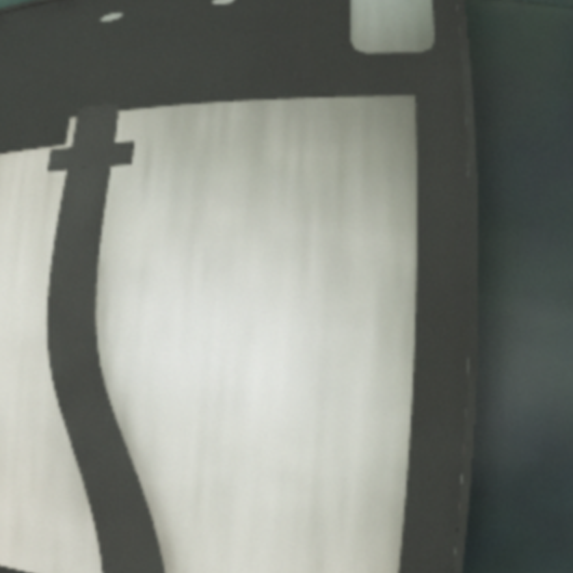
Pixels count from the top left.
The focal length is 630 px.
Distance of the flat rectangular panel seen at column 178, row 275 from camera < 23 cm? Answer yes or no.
yes
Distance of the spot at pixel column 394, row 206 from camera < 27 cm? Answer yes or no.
yes
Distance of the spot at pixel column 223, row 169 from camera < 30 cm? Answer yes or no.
yes
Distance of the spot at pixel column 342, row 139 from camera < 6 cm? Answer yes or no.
no
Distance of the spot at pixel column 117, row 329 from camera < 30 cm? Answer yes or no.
yes
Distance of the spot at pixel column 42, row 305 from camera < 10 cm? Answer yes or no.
no
